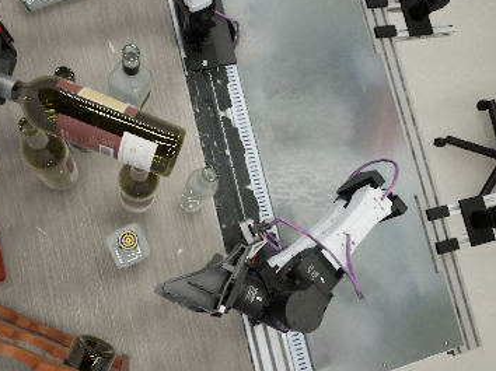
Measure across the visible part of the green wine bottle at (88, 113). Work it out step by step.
True size ≈ 7.2 cm
Opposite edges: (77, 144), (97, 92)
Apparent size = √((97 − 77)² + (144 − 92)²) = 56 px
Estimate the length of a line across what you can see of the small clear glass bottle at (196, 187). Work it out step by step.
True size ≈ 5.9 cm
Opposite edges: (185, 181), (212, 196)
Apparent size = √((212 − 185)² + (196 − 181)²) = 31 px
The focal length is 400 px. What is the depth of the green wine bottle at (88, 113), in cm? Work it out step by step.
Distance from the camera = focal length × true size / apparent size = 400 × 7.2 / 56 = 51.4 cm
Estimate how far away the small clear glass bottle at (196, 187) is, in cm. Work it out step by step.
Distance from the camera = focal length × true size / apparent size = 400 × 5.9 / 31 = 76.1 cm
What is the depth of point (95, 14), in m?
0.941
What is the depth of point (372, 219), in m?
0.696
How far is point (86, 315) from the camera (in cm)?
84.0
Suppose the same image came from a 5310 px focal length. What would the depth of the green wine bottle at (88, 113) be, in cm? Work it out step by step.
Distance from the camera = focal length × true size / apparent size = 5310 × 7.2 / 56 = 682.7 cm
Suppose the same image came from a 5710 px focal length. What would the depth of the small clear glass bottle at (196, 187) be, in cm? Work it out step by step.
Distance from the camera = focal length × true size / apparent size = 5710 × 5.9 / 31 = 1086.7 cm
